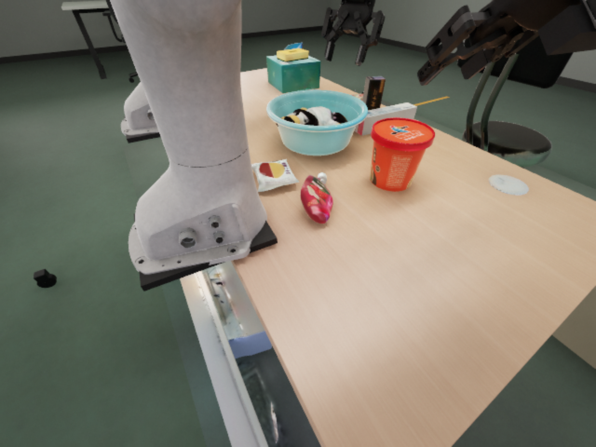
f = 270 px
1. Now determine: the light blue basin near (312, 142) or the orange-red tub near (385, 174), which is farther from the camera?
The farther one is the light blue basin.
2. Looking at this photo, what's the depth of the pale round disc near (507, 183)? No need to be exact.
About 22 inches.
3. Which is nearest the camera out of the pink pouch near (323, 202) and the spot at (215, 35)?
The nearer one is the spot at (215, 35).
